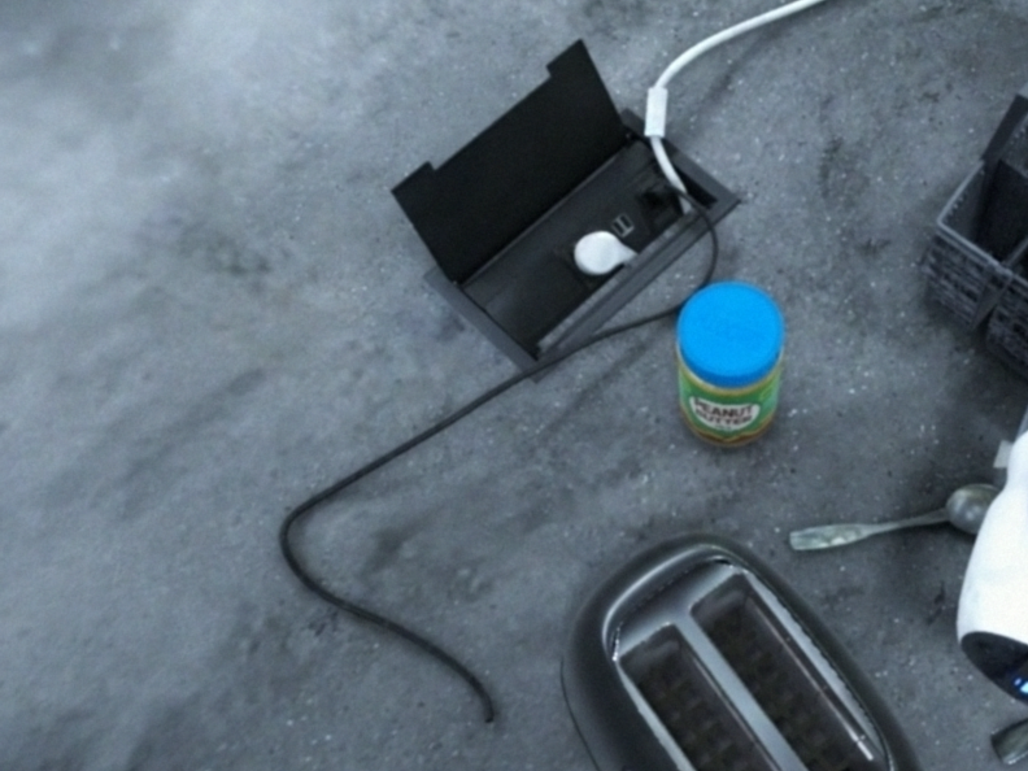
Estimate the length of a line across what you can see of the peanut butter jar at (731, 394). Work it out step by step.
Real size ≈ 7.0 cm
Edges: (680, 394), (777, 395)
Apparent size = √((777 - 680)² + (395 - 394)²) = 97 px
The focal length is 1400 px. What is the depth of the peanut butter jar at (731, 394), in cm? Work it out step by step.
Distance = focal length · real size / apparent size = 1400 · 7.0 / 97 = 101.0 cm
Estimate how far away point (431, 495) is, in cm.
103.5
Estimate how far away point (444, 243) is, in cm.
110.6
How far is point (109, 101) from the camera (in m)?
1.205
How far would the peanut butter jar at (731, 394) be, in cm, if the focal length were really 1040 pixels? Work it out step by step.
Distance = focal length · real size / apparent size = 1040 · 7.0 / 97 = 75.1 cm
